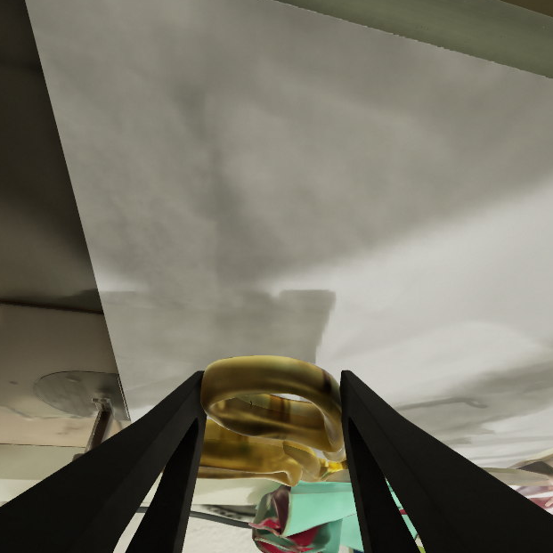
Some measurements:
The scissors located at (x=249, y=449) closer than pixel (x=231, y=142)?
nope
Pixel (x=318, y=400) closer than pixel (x=492, y=369)?
yep
Pixel (x=249, y=188) closer than pixel (x=497, y=360)?
yep
depth from camera for pixel (x=217, y=115)
Roughly is fine.
8 cm
Now find how far the scissors located at (x=249, y=449) is from pixel (x=497, y=360). Roughly is fine.
13 cm
Say the depth of pixel (x=132, y=206). Roughly is fine.
10 cm
Give the 3D distance separating pixel (x=249, y=188) and pixel (x=217, y=115). Roughly is fine.
2 cm
